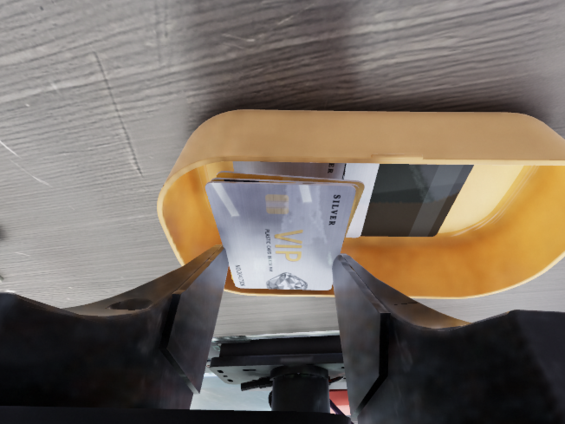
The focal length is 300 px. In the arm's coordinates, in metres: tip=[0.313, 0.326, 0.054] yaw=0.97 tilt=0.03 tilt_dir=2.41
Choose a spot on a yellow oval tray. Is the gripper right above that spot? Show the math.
Yellow oval tray: at (548, 205)
Where the gripper would land: (285, 202)
Offset right in the image ≈ 0.131 m
Offset up in the image ≈ 0.014 m
Image right, in the arm's axes = (cos(yaw), sin(yaw)) = (cos(0.97), sin(0.97)) = (0.565, 0.825)
Image up, in the arm's axes = (-sin(yaw), cos(yaw)) = (-0.825, 0.565)
Move = offset right · image right + offset up · image up = 0.131 · (0.565, 0.825) + 0.014 · (-0.825, 0.565) = (0.062, 0.116) m
Target = tip + move = (0.313, 0.326) + (0.062, 0.116) = (0.375, 0.442) m
Length of the move = √(0.062² + 0.116²) = 0.132 m
Lined up (within 0.02 m)? 0.132 ≥ 0.02, so no
